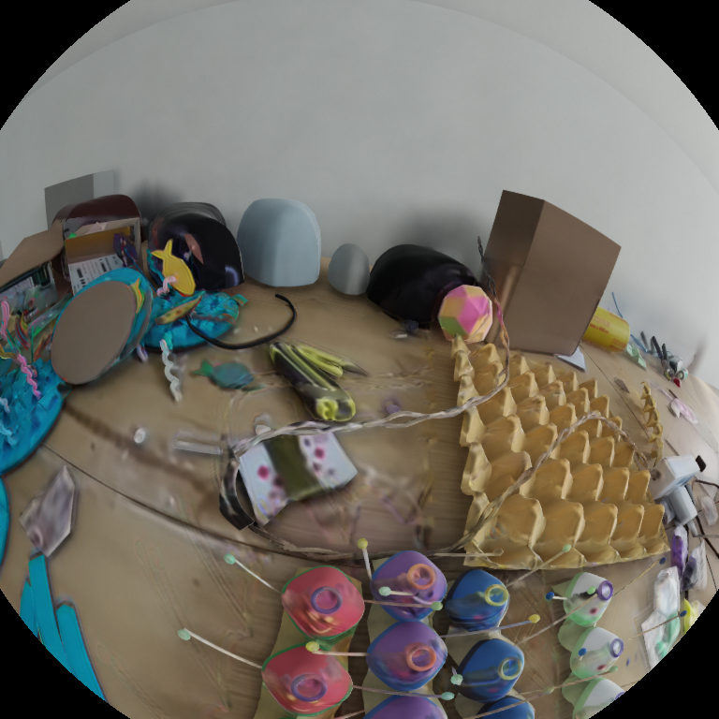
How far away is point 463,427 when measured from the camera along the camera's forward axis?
25.0cm

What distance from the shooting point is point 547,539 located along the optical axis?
0.566ft

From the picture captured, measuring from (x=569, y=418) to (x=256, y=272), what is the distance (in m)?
0.52

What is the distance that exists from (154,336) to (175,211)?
306 millimetres

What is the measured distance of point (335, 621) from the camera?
0.11 m

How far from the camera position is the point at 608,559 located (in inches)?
5.46

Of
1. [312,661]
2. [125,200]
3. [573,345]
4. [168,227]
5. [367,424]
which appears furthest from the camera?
[125,200]

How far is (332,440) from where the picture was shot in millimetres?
242

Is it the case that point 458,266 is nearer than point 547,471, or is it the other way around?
point 547,471

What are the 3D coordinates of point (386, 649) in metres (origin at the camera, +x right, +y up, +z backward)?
(0.014, -0.150, -0.099)

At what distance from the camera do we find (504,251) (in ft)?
1.37

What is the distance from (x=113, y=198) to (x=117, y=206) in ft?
0.12

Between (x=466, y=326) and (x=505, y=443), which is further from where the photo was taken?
(x=466, y=326)

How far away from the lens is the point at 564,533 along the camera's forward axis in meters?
0.17

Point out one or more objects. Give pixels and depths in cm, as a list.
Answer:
- brown cardboard box [543, 243]: 35.5 cm
- light blue-grey dome [286, 240]: 44.0 cm

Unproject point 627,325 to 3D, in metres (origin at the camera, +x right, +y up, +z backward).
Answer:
(0.704, 0.090, -0.540)

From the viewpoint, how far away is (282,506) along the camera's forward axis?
18.4 centimetres

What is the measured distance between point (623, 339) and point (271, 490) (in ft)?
2.73
